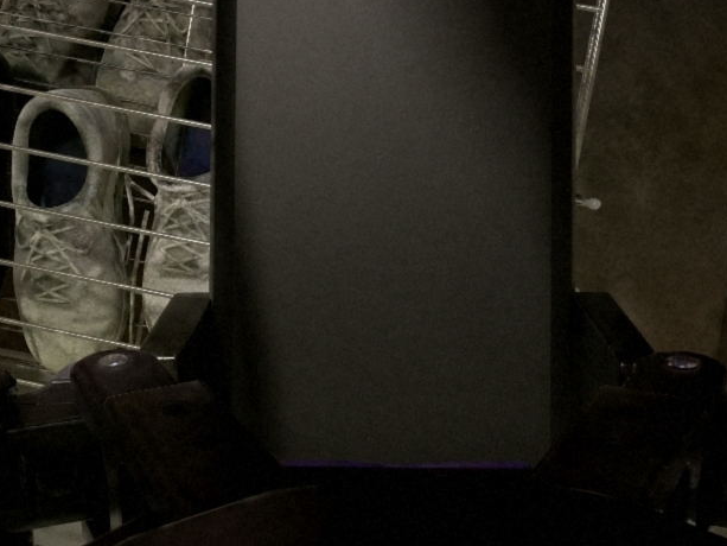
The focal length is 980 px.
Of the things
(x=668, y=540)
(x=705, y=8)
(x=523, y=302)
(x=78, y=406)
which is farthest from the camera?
(x=705, y=8)

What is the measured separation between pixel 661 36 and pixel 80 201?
24.40 inches

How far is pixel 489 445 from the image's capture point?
0.169 meters

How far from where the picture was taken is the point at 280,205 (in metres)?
0.170

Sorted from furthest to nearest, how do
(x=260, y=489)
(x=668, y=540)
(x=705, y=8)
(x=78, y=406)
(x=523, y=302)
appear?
(x=705, y=8)
(x=523, y=302)
(x=78, y=406)
(x=260, y=489)
(x=668, y=540)

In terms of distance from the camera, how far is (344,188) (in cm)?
17.0

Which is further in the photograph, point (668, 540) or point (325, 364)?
point (325, 364)

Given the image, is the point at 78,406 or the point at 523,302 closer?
the point at 78,406

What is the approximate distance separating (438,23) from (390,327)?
5.3cm

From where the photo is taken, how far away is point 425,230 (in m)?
0.170

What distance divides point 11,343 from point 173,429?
1097 mm

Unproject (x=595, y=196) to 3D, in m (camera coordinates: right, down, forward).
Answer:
(0.250, -0.082, 1.057)

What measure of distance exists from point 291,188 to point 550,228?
4.5cm

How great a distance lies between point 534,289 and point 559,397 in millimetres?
19

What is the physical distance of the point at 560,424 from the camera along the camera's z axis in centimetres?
16.9

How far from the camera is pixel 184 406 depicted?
110 mm

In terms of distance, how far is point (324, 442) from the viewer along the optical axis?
169mm

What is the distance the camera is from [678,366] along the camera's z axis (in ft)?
0.437

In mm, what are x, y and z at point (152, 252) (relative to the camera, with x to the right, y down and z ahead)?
(-191, -19, 890)

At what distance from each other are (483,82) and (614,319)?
0.152 ft

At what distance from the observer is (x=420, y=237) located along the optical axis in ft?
0.557

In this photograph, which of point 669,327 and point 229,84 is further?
point 669,327

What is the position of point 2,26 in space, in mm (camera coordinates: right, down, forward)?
(-186, -127, 508)
